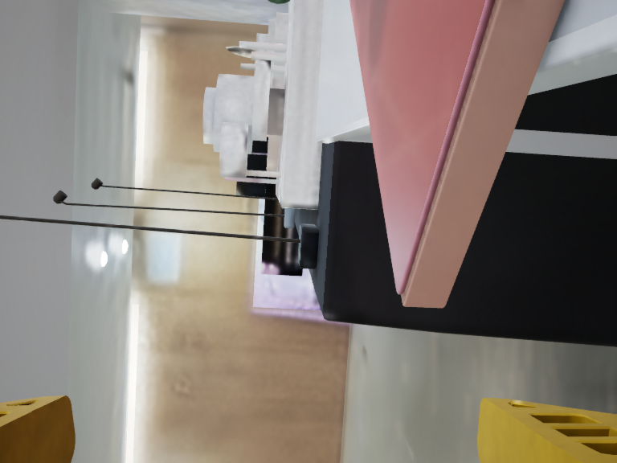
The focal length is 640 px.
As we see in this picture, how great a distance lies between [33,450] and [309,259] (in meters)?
0.762

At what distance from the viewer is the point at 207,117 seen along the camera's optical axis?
102.6 cm

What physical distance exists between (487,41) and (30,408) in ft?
0.376

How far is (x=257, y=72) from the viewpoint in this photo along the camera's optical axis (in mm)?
991

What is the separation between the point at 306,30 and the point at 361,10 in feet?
2.226

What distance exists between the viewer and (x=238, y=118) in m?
1.017

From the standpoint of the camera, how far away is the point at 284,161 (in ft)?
2.995

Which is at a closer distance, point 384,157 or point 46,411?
point 46,411

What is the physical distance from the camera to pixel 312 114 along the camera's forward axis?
909 mm

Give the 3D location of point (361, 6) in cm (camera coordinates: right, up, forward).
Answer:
(2.1, 8.7, 24.8)

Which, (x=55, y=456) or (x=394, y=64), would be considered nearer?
(x=55, y=456)

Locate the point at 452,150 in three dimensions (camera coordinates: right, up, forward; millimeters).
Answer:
(29, 16, 128)

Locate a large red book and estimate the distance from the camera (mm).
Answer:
(419, 68), 151 mm

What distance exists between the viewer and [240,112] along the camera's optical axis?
1016mm

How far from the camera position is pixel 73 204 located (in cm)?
153.6

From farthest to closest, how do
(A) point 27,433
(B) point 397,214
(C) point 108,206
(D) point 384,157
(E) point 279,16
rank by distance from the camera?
(C) point 108,206
(E) point 279,16
(D) point 384,157
(B) point 397,214
(A) point 27,433

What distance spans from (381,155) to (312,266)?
0.702 metres

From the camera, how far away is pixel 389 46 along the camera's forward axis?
7.47 inches

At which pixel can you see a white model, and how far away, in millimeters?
[227,120], 1017 millimeters
